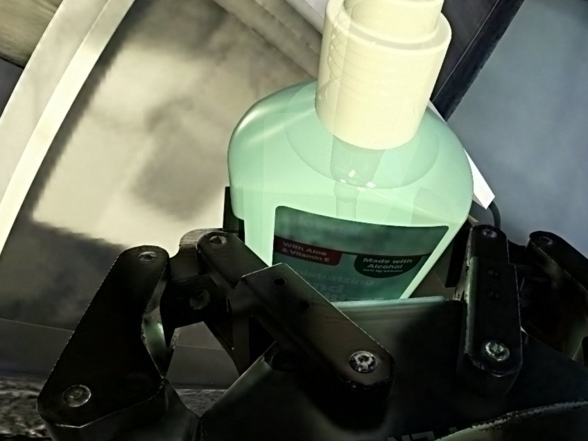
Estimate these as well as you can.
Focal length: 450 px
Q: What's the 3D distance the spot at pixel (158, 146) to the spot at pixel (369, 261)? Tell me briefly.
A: Looks like 269 mm.
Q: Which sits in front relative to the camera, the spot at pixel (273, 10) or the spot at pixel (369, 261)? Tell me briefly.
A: The spot at pixel (369, 261) is the nearer one.
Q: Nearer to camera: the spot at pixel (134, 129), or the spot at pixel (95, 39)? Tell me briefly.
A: Closer: the spot at pixel (95, 39)
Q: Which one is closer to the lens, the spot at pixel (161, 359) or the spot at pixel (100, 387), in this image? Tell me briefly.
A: The spot at pixel (100, 387) is the nearer one.
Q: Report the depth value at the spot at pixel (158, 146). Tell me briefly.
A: I'd estimate 354 mm.
